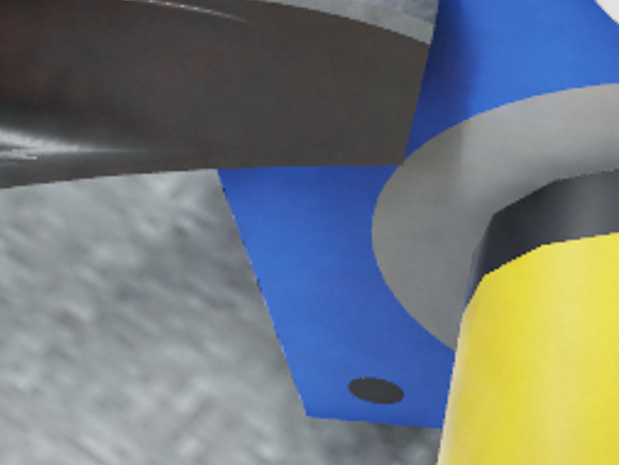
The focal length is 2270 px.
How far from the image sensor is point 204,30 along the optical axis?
0.174 m

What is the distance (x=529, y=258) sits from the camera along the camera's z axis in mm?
195

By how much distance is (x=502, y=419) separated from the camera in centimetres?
18.8

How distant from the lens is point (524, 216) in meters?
0.199

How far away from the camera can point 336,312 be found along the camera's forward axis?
8.95 inches

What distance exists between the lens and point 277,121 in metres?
0.184

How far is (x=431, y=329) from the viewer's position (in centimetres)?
22.7

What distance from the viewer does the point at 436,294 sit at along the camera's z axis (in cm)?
22.1

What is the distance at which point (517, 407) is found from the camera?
7.37 inches
